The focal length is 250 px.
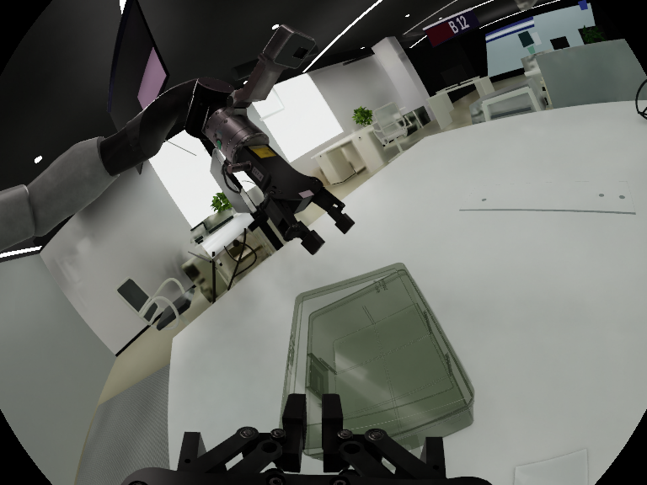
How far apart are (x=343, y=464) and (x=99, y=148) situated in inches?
16.08

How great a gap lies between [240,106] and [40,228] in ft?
1.19

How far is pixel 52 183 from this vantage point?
0.628 ft

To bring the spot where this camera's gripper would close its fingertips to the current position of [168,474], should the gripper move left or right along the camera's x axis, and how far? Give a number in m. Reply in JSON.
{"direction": "left", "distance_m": 0.035}

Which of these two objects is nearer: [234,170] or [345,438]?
[345,438]

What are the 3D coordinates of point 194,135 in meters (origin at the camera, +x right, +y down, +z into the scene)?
(-0.186, -0.153, 0.305)

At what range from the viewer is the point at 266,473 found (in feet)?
0.14

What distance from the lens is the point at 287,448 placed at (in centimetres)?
6.1

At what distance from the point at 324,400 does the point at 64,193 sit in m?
0.40

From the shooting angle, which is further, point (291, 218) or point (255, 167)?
point (255, 167)

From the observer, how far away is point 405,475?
0.148ft

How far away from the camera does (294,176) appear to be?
0.28 metres

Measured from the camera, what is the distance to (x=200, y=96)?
0.27 m

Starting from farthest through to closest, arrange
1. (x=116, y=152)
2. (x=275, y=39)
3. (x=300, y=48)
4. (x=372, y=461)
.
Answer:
(x=116, y=152) > (x=300, y=48) > (x=275, y=39) > (x=372, y=461)

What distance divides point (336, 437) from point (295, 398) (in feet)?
0.09

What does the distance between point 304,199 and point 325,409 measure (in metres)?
0.21

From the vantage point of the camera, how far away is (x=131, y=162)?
262 millimetres

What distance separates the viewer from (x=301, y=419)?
74mm

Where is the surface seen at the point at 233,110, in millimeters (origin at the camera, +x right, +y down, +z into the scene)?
(-112, -164, 269)

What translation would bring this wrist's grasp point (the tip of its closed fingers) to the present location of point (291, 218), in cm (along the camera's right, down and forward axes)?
(-2.6, -9.4, 14.3)

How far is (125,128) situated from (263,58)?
21.1 centimetres

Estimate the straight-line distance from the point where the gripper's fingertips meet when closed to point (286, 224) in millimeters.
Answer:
176

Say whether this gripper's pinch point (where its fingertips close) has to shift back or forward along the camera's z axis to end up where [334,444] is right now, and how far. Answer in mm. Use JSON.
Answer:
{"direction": "back", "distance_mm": 29}

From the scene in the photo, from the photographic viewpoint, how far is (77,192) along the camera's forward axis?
0.721 ft

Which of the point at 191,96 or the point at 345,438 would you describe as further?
the point at 191,96

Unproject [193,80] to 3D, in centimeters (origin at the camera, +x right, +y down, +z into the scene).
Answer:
(-20.0, -24.9, 29.2)

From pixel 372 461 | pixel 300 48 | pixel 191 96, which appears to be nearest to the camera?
pixel 372 461
